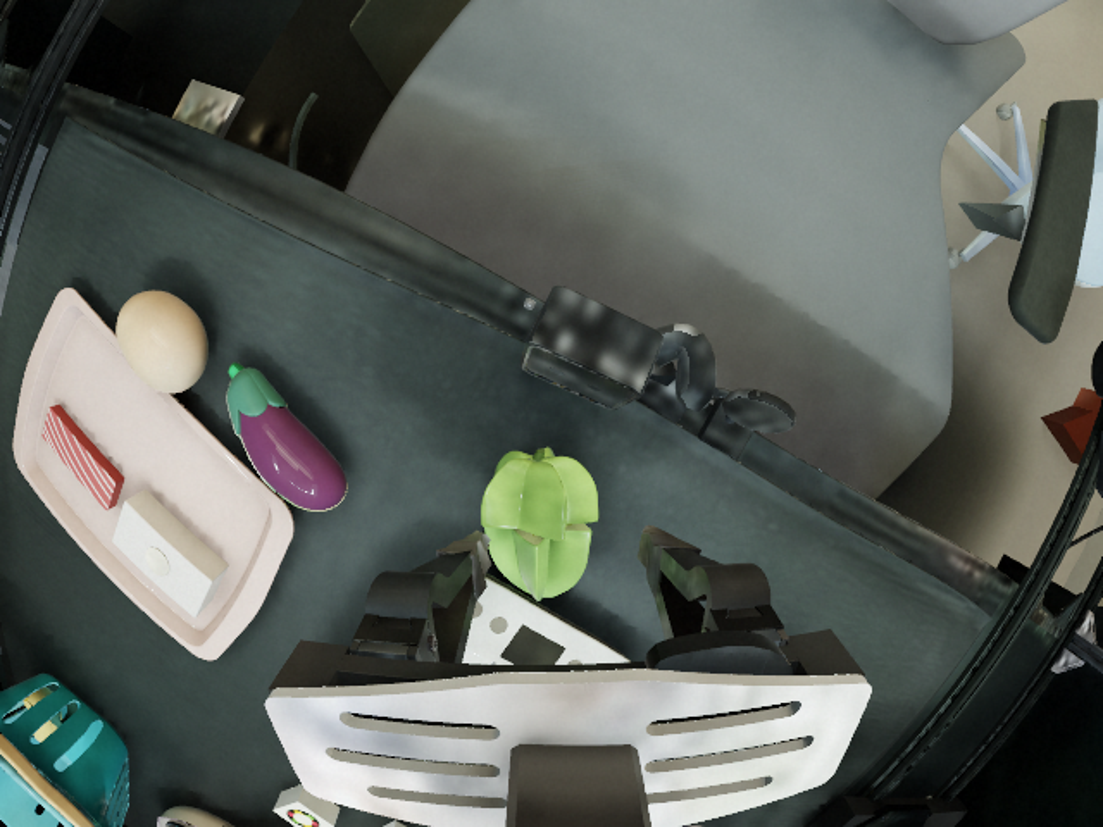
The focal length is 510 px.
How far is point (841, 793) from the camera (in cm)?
33.0
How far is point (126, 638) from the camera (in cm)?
26.2
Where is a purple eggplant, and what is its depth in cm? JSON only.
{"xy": [274, 459], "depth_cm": 20.7}
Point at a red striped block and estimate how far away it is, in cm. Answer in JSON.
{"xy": [97, 466], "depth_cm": 22.2}
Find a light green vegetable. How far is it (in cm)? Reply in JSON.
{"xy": [555, 500], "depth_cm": 20.2}
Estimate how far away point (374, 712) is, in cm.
9.6
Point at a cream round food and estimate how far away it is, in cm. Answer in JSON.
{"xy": [157, 347], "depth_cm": 18.4}
